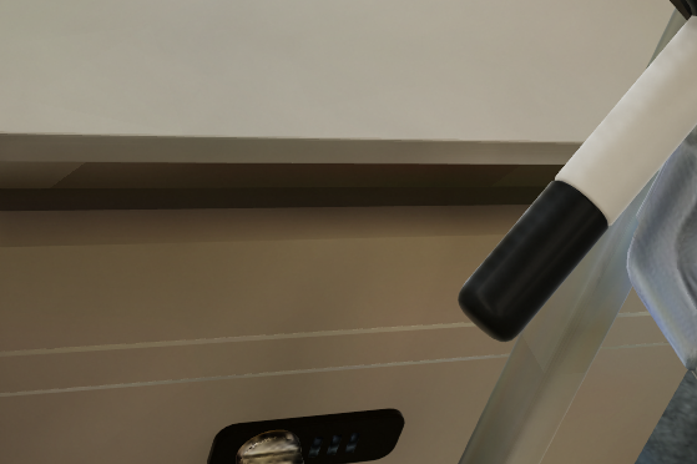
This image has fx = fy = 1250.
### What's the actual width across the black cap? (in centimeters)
1.0 centimeters

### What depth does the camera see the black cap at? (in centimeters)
17.7 centimeters

